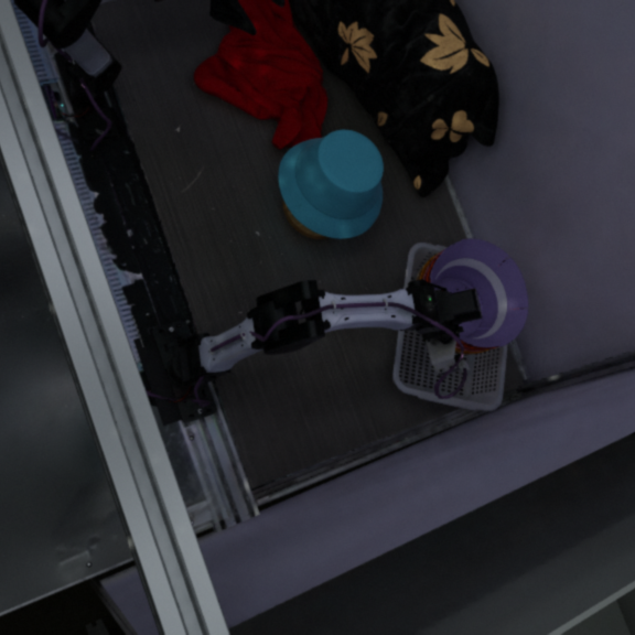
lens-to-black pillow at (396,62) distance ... 5 feet
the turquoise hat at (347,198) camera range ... 5 feet
